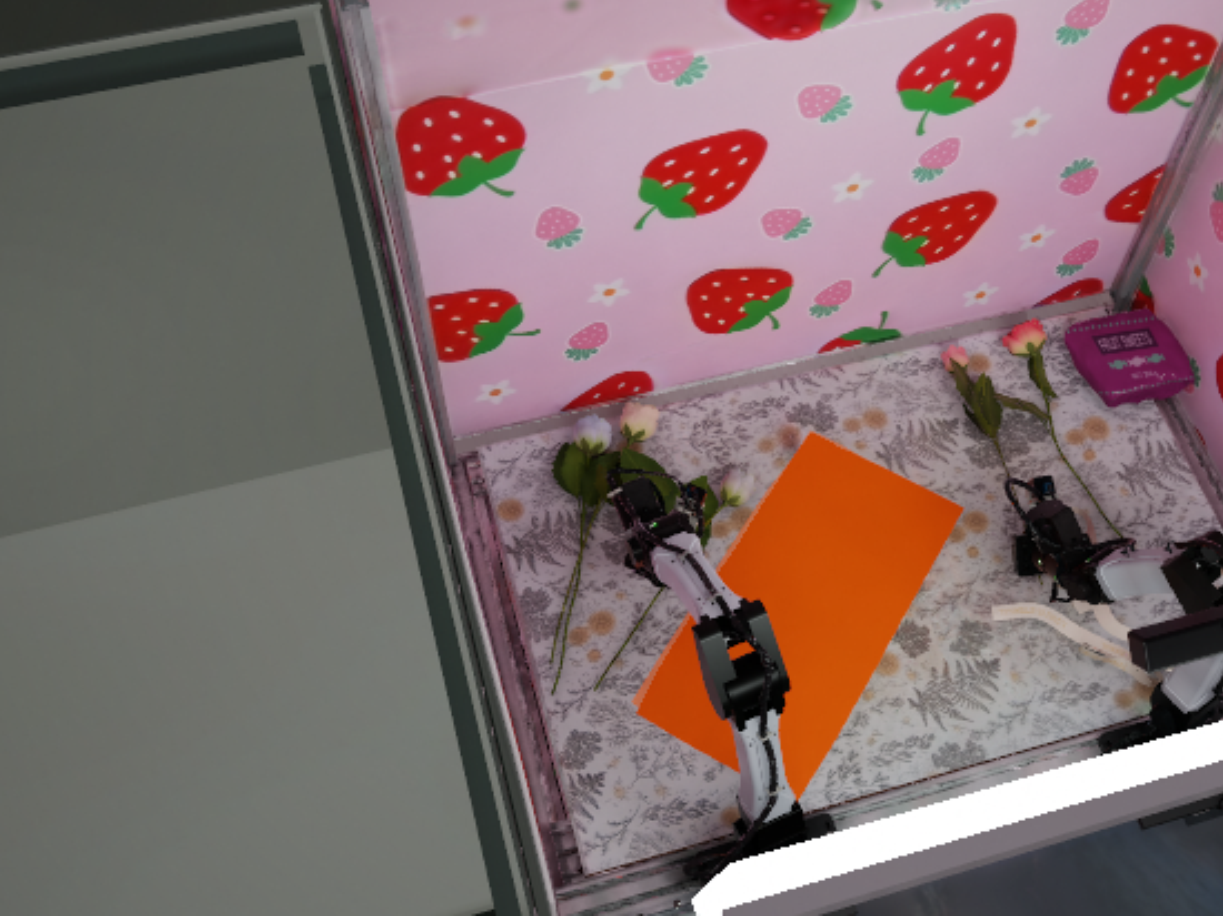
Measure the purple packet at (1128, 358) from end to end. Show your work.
True size ≈ 17.5 cm
Endpoints: (1076, 369), (1182, 348)
Apparent size = √((1182 - 1076)² + (369 - 348)²) = 108 px
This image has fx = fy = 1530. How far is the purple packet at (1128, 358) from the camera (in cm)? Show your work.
Distance = focal length × true size / apparent size = 1530 × 17.5 / 108 = 247.9 cm
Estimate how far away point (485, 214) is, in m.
2.051
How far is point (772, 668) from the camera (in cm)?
179.8
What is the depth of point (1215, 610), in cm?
134.9
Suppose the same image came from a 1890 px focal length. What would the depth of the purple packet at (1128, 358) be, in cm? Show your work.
Distance = focal length × true size / apparent size = 1890 × 17.5 / 108 = 306.2 cm
